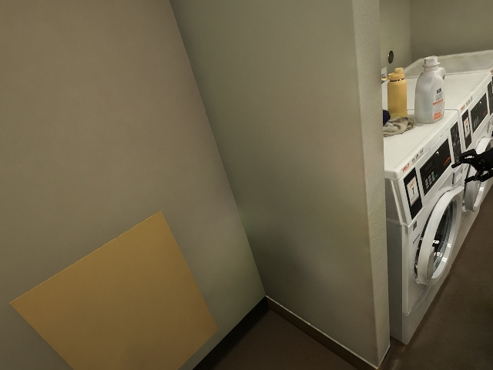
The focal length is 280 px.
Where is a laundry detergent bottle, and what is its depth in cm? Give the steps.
Location: (434, 79)
Edge pixels: (428, 123), (431, 64)
Size in pixels = √((431 − 428)² + (123 − 64)²) = 59 px
Actual size ≈ 26.9 cm
Depth = focal length × actual size / size in pixels = 280 × 26.9 / 59 = 127.7 cm
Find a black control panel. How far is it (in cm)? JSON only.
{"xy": [442, 157], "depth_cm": 132.2}
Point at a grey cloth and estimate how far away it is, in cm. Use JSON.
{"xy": [390, 126], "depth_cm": 136.9}
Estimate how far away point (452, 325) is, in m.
1.607
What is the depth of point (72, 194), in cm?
105.4
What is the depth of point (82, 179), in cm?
106.7
